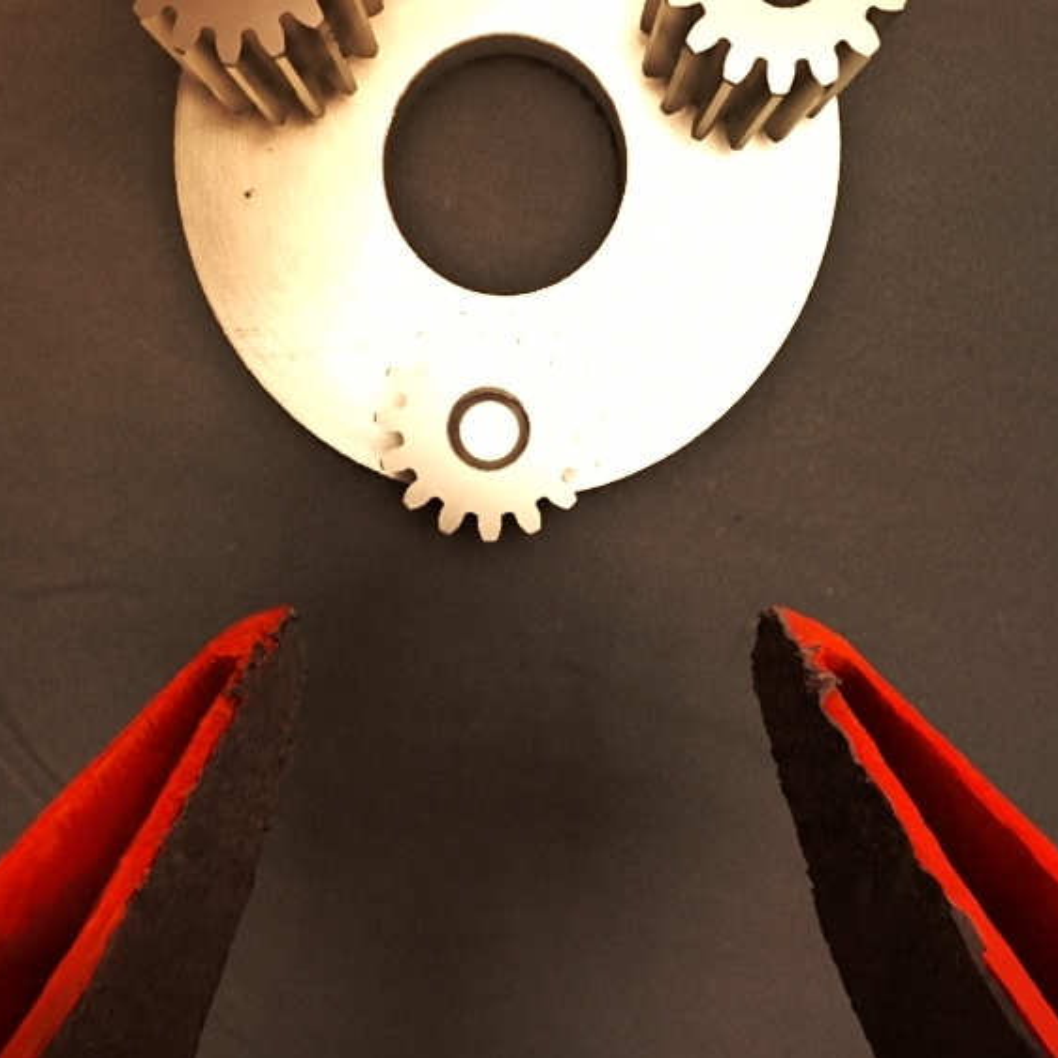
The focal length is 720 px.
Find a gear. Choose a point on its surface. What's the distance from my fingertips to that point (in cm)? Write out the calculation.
Where the fingertips would meet: at (528, 650), depth: about 10.2 cm
Gear: at (545, 460), depth: about 13.3 cm
Ahead = object depth - fingertip depth = 13.3 - 10.2 = 3.1 cm
Right of the fingertips: about 0.3 cm
Down from the fingertips: about -3.0 cm
Distance = sqrt(ahead^2 + right^2 + down^2) = sqrt(3.1^2 + 0.3^2 + (-3.0)^2) = 4.3 cm
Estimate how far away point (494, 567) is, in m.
0.170
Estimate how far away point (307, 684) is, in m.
0.175
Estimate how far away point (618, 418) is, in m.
0.157
